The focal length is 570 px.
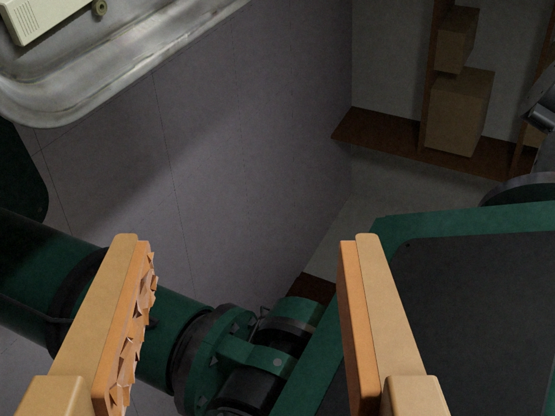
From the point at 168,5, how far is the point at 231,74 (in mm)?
1657

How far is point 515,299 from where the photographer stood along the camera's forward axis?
39.4cm

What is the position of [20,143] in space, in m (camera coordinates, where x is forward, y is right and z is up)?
(1.020, -0.456, 0.115)

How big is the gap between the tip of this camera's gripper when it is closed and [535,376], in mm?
294

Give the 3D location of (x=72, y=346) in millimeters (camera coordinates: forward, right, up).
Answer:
(87, -31, -21)

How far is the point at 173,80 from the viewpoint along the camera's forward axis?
69.15 inches

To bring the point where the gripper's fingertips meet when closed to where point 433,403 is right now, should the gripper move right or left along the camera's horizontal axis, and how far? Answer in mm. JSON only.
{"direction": "right", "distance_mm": 26}

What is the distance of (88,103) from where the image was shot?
1.138 feet

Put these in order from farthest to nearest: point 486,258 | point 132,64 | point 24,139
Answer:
point 24,139 → point 486,258 → point 132,64

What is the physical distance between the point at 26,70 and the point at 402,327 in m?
0.306

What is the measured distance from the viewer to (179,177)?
1937 millimetres

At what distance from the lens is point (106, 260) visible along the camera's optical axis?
0.339ft

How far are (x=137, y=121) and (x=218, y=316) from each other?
1198mm

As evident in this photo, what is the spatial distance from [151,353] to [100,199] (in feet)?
3.664

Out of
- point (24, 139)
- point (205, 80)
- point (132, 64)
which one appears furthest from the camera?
point (205, 80)

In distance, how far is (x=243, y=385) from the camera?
1.722 feet

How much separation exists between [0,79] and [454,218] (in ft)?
1.212

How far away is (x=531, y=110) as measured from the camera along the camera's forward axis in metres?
0.622

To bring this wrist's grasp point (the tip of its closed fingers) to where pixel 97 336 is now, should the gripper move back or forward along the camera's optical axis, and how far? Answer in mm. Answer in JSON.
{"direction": "back", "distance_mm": 24}

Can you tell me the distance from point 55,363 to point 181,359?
1.583ft

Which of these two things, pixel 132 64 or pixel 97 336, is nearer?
pixel 97 336

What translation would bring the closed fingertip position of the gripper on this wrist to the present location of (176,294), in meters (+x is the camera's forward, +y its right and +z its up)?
(0.511, -0.103, -0.083)

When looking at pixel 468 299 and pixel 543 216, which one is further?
pixel 543 216

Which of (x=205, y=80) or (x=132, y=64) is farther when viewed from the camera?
(x=205, y=80)

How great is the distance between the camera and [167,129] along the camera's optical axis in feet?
5.905

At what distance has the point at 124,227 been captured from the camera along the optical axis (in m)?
1.746

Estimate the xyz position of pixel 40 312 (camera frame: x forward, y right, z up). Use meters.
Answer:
(0.598, -0.246, -0.109)
